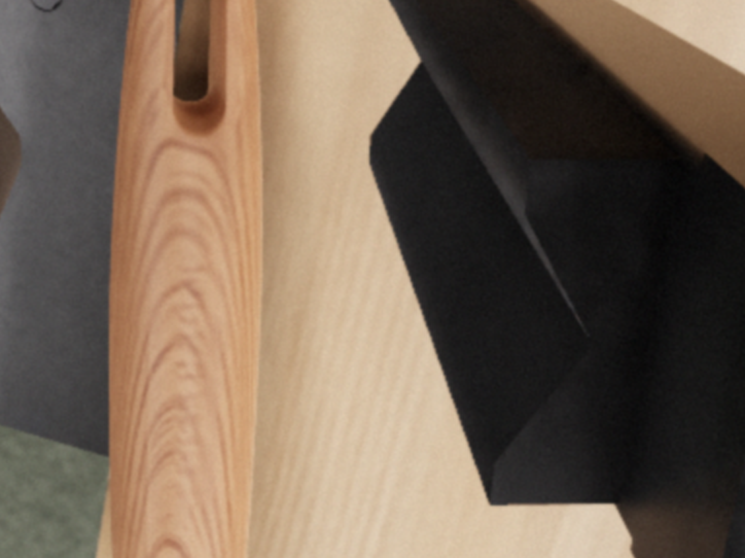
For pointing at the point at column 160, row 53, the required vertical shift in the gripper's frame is down.
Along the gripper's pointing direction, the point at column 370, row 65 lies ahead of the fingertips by 6.2 cm.
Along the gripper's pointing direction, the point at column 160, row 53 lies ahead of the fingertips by 5.1 cm.
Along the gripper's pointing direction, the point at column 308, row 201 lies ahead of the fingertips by 6.2 cm.
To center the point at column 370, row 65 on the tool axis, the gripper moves 2.6 cm right and 1.8 cm down.
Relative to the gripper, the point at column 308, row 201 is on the right.
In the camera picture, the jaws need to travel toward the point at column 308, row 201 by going down.
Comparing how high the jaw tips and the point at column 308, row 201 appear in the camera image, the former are higher.
